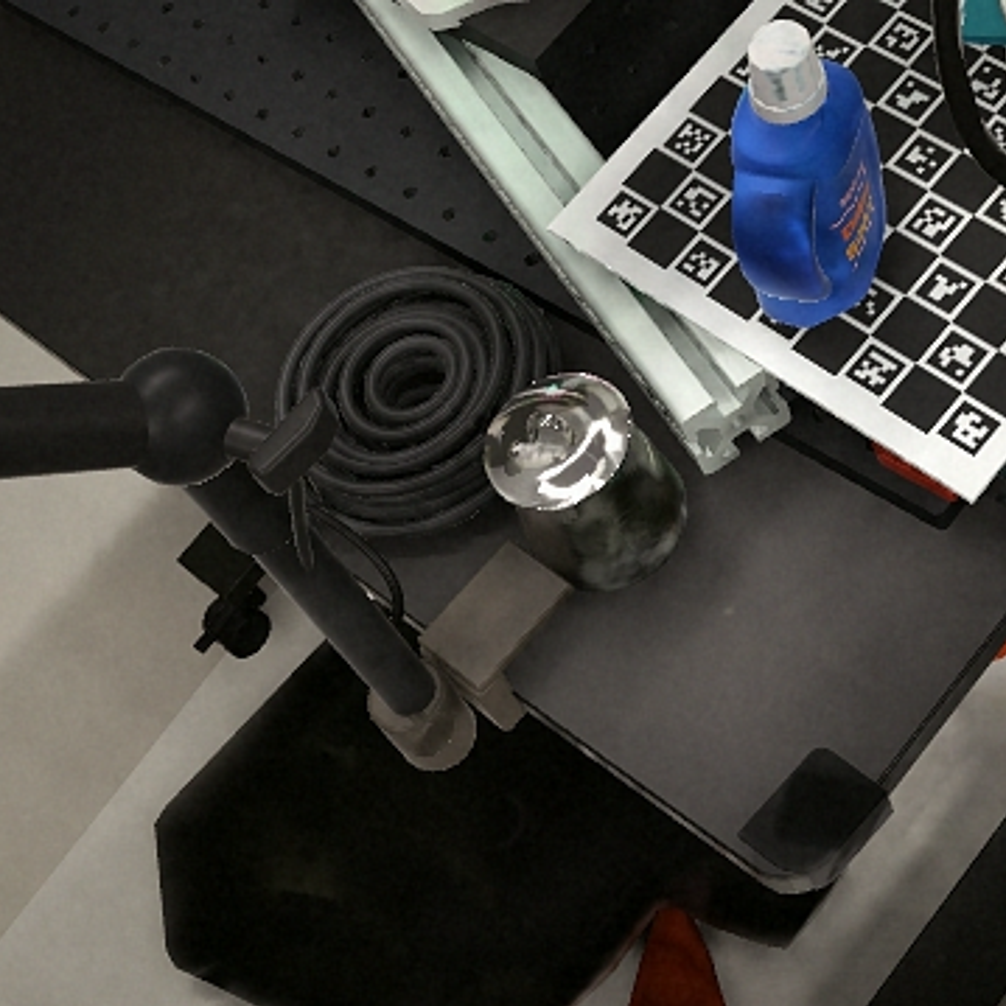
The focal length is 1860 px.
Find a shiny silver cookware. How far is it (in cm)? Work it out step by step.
Location: (536, 463)
Edges: (484, 442), (629, 442)
Size in pixels = 629 − 484 = 145 px
Real size ≈ 5.5 cm
Depth = focal length × real size ÷ size in pixels = 1860 × 5.5 ÷ 145 = 70.6 cm
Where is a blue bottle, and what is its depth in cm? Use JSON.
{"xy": [825, 264], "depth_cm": 63.6}
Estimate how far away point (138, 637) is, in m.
1.740
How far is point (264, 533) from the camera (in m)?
0.566
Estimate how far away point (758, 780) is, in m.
0.659
